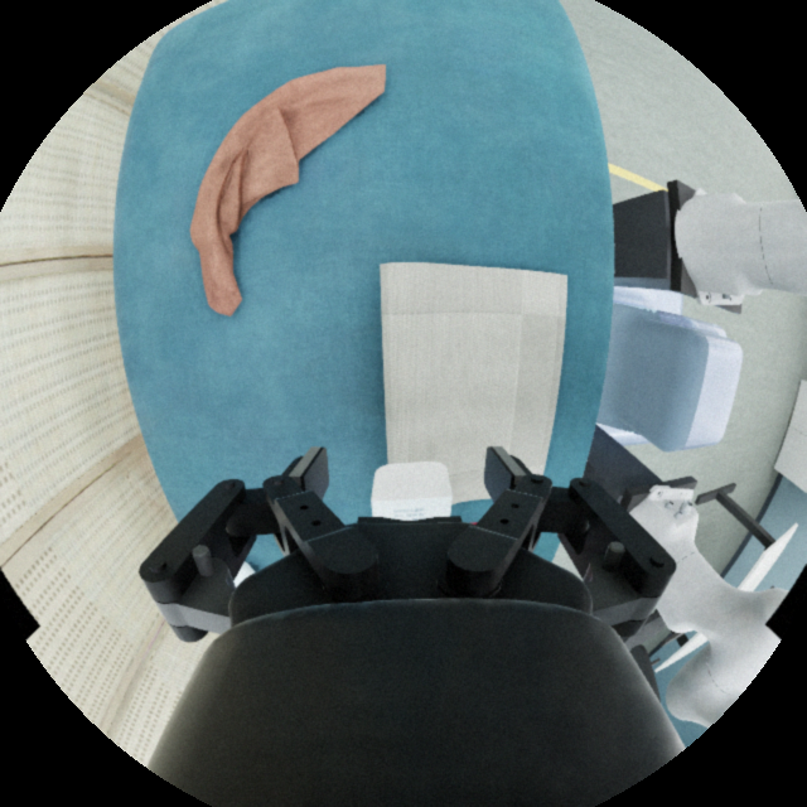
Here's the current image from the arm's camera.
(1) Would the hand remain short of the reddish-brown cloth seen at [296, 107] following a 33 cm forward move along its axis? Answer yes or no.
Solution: No
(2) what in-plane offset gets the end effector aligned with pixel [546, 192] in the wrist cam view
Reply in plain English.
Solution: 16.5 cm right and 24.4 cm up.
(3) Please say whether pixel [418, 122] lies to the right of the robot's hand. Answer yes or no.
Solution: Yes
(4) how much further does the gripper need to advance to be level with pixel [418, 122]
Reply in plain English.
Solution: Approximately 16.2 cm.
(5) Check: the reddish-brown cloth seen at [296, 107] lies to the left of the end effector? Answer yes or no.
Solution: Yes
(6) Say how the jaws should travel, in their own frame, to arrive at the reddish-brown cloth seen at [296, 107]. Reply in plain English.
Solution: You'd move 12.3 cm left, 34.6 cm up and 14.4 cm forward.
